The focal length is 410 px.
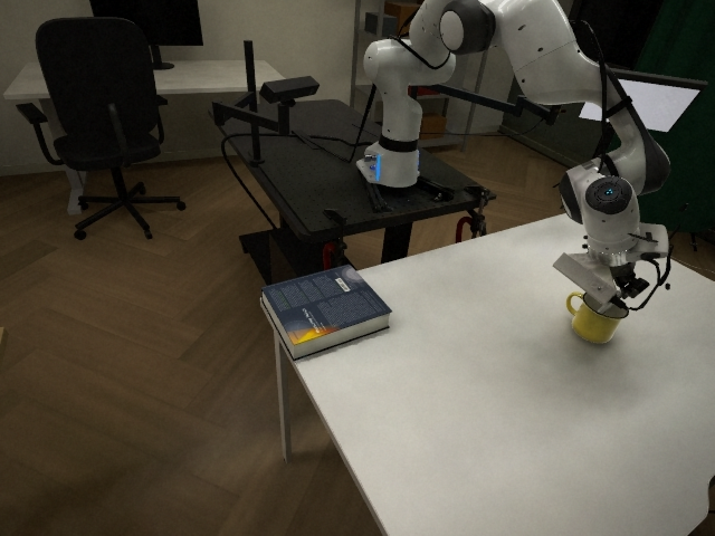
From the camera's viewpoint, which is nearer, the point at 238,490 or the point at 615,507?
the point at 615,507

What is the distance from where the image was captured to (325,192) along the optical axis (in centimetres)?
127.0

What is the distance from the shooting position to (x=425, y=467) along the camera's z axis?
69.4 centimetres

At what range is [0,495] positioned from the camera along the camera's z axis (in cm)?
127.4

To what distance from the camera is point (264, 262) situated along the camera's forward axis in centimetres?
213.8

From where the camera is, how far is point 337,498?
133.6 centimetres

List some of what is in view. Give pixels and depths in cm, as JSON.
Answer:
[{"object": "dark blue book", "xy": [332, 298], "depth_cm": 95.3}]

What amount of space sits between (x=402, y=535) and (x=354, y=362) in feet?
1.087

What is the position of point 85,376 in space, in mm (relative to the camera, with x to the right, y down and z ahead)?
(-1075, 430, 1637)

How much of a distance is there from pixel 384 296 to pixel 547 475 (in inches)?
20.10

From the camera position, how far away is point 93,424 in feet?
4.851

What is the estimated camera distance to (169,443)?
144.2cm

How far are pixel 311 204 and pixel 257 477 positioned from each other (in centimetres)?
91.5

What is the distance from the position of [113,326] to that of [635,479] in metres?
1.948

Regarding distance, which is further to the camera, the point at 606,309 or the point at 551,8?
the point at 606,309

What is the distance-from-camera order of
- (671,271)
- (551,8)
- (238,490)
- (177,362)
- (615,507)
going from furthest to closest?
(177,362) > (238,490) > (671,271) > (551,8) > (615,507)

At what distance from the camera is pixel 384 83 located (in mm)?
1093

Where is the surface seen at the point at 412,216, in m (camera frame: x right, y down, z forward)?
(0.164, -0.154, 1.227)
